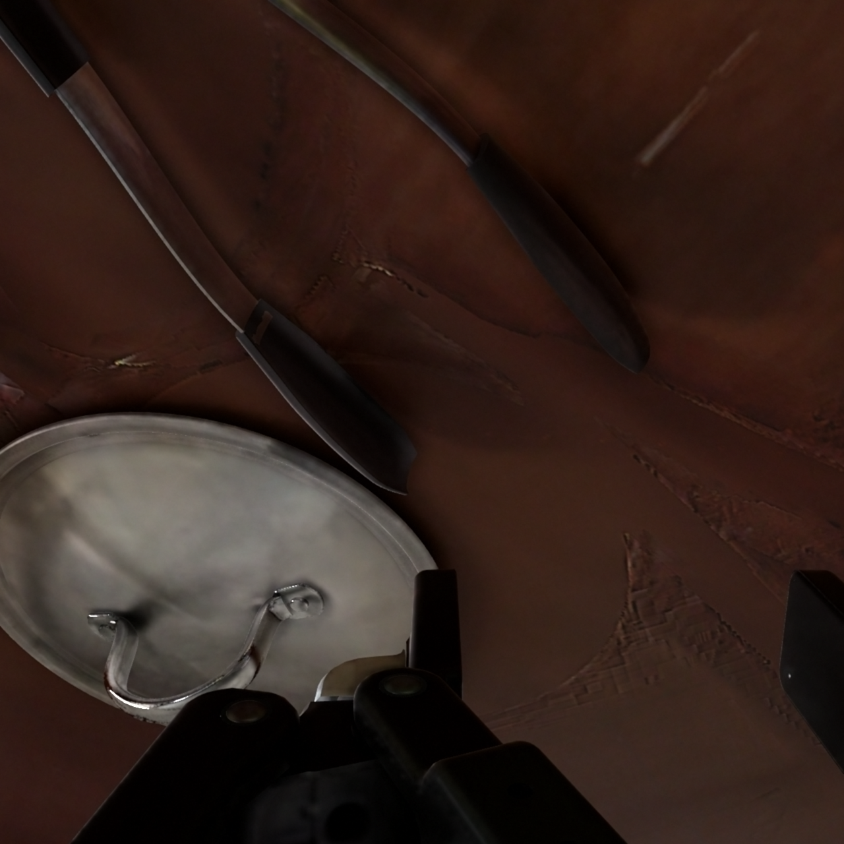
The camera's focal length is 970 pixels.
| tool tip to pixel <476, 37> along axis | 0.09 m |
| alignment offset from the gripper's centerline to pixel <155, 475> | 0.12 m to the left, 0.03 m down |
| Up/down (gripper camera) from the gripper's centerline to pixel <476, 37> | up |
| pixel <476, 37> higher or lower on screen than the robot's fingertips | higher |
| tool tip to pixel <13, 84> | 0.20 m |
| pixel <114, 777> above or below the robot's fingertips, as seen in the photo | below |
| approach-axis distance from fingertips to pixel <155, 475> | 0.16 m |
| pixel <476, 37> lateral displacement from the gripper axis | 0.02 m to the left |
